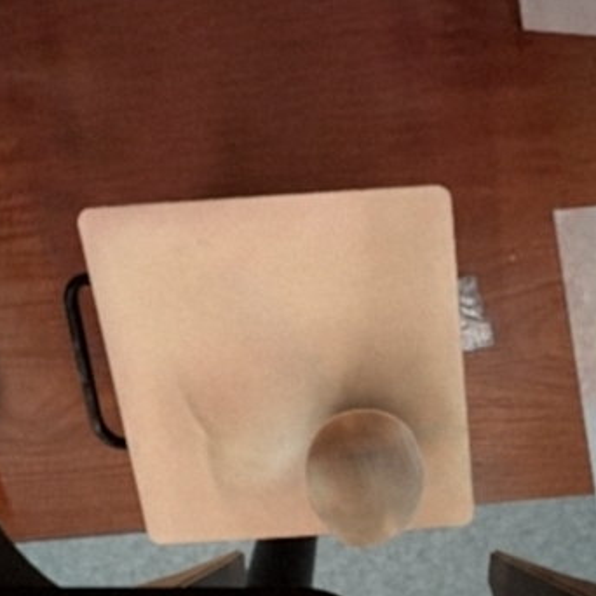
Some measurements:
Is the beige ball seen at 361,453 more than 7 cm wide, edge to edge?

nope

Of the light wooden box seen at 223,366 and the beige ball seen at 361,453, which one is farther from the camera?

the light wooden box

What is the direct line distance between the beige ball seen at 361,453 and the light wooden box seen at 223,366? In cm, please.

7.5 cm

